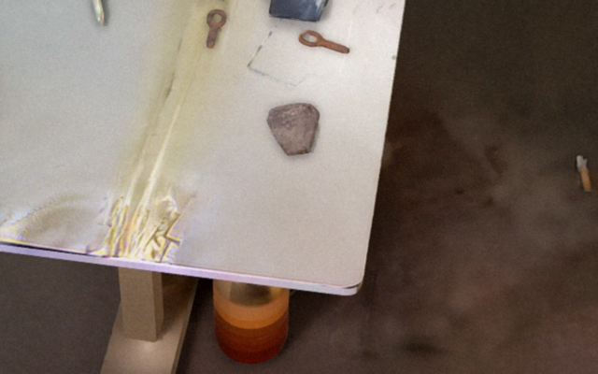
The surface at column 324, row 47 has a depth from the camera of 182 centimetres.
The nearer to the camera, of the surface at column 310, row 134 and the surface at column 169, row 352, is the surface at column 310, row 134.
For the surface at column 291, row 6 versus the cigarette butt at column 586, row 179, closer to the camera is the surface at column 291, row 6.
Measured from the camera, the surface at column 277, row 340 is 209 centimetres away.
